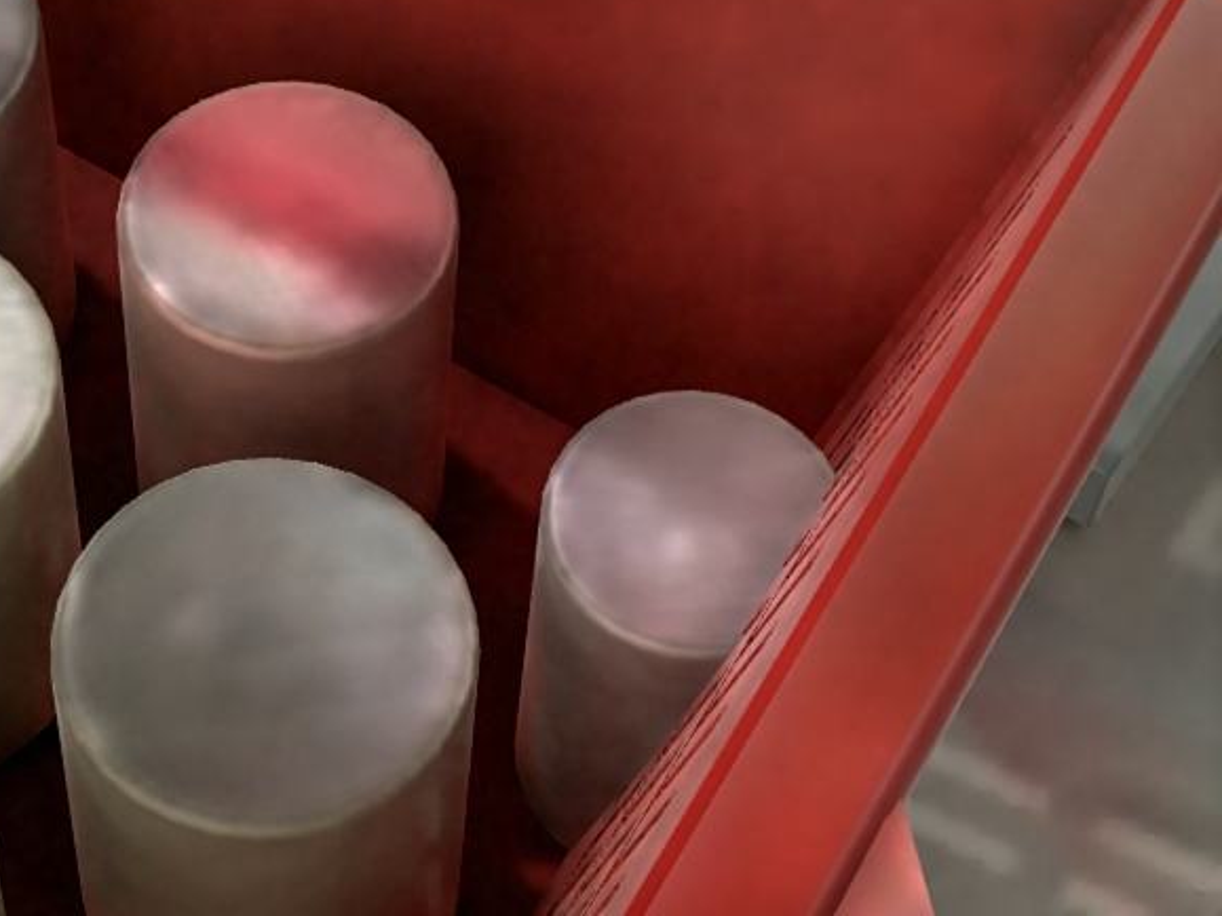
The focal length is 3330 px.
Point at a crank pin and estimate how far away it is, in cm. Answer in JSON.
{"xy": [235, 699], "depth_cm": 43.1}
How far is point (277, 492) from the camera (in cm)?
44.9
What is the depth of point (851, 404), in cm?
51.0
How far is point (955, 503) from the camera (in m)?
0.37
